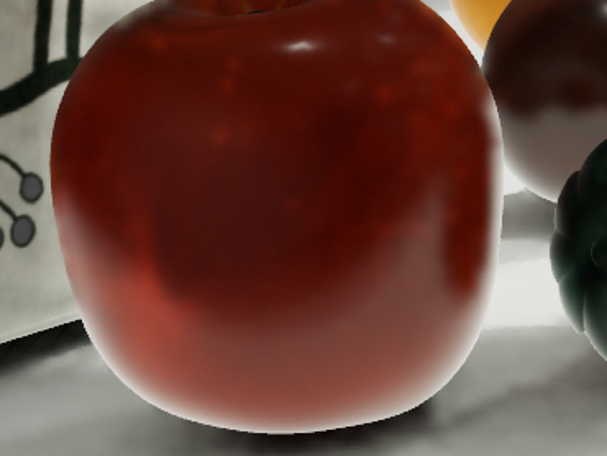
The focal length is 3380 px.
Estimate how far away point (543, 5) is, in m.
0.684
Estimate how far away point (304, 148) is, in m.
0.532
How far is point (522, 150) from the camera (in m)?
0.685
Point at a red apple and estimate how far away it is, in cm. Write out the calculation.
Location: (225, 169)
Endpoints: (55, 222), (503, 188)
Apparent size = sqrt((503 - 55)^2 + (222 - 188)^2) = 449 px
Real size: about 7.3 cm
Depth = focal length * real size / apparent size = 3380 * 7.3 / 449 = 55.0 cm
